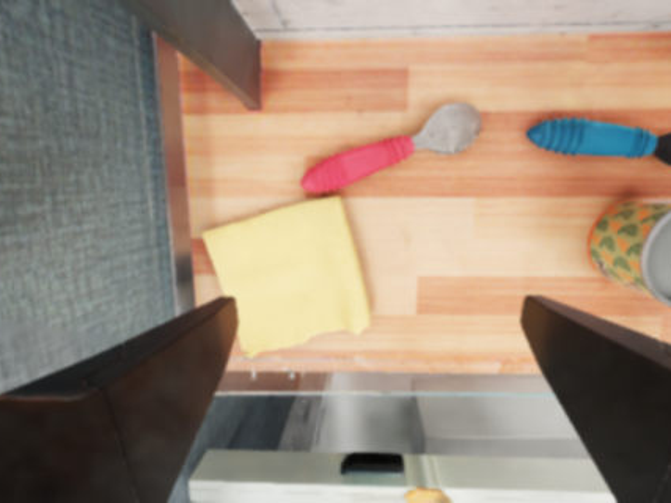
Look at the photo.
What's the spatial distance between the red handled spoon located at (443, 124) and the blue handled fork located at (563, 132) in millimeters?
80 mm

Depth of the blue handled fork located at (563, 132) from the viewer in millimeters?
234 mm

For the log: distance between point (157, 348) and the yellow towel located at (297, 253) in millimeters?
196 mm

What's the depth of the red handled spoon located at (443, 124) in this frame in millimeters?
240 mm

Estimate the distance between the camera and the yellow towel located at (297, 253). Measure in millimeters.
269 mm

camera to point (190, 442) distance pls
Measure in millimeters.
86 mm

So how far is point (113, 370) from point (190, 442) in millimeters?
31 mm

